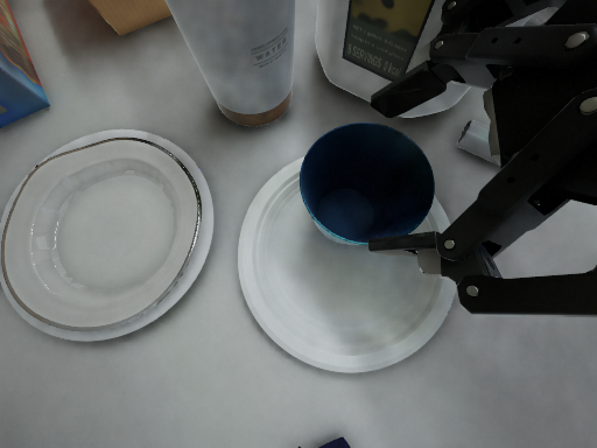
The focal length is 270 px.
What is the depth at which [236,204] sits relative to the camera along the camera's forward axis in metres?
0.241

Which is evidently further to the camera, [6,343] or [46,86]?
[46,86]

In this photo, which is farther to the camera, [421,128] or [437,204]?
[421,128]

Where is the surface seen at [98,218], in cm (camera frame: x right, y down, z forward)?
(-17.4, -0.5, 23.2)

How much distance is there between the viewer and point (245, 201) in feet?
0.794

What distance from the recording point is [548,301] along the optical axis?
8.0 centimetres

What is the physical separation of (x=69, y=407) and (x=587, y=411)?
1.297 ft

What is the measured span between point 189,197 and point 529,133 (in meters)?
0.217

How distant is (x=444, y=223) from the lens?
222 mm

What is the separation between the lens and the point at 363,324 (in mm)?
216

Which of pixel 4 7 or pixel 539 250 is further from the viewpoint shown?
pixel 4 7

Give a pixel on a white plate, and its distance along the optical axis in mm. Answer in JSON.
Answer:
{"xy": [62, 264], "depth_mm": 223}

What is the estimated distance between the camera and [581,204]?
0.799 feet

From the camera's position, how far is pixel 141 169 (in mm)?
239

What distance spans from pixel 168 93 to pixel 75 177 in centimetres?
11.7

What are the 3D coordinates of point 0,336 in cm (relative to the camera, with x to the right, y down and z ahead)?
(-23.9, 9.0, 21.3)

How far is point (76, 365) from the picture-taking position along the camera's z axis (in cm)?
20.9

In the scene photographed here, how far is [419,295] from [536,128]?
0.155 meters
